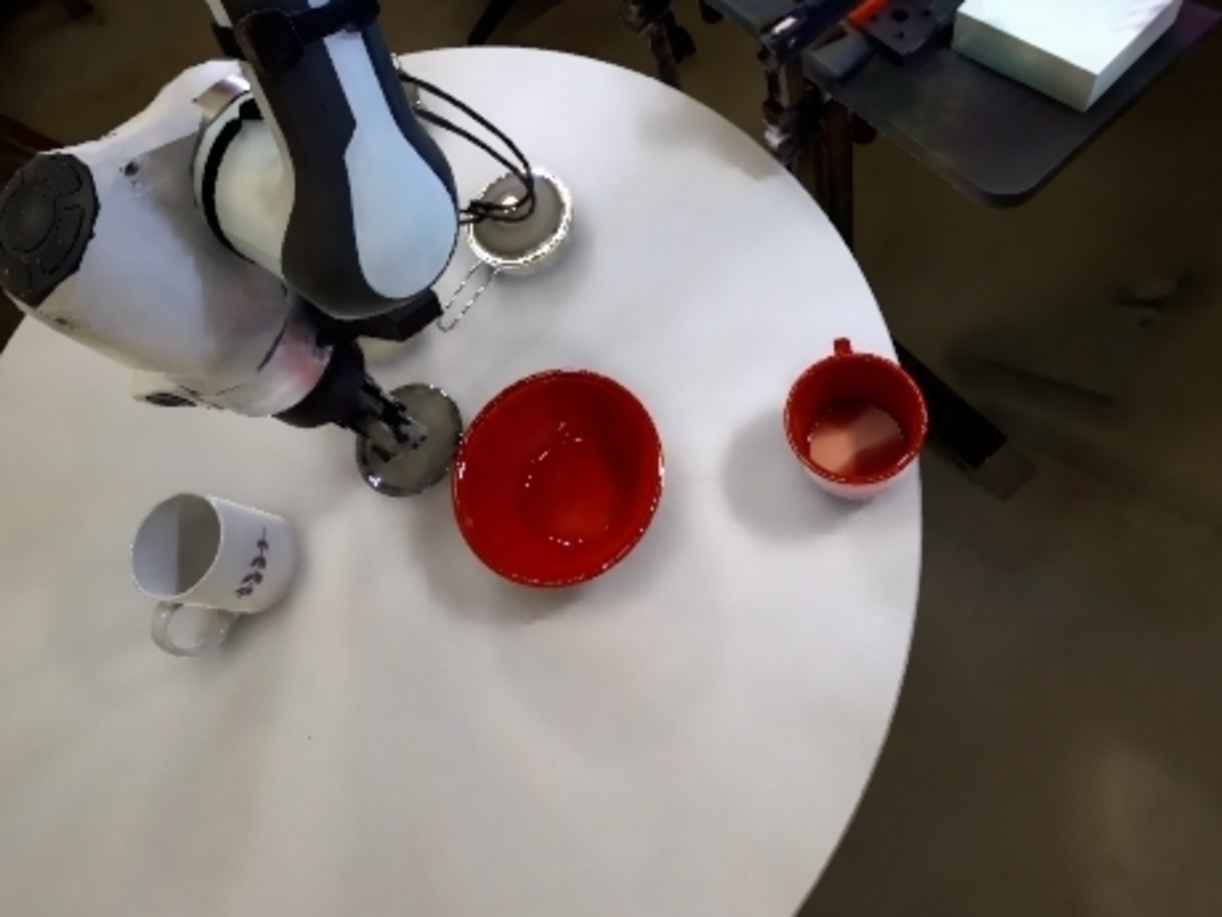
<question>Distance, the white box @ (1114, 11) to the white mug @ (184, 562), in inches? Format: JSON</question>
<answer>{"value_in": 31.0}</answer>
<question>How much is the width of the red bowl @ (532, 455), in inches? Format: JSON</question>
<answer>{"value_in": 6.4}</answer>
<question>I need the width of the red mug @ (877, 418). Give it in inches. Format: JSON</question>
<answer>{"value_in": 3.7}</answer>
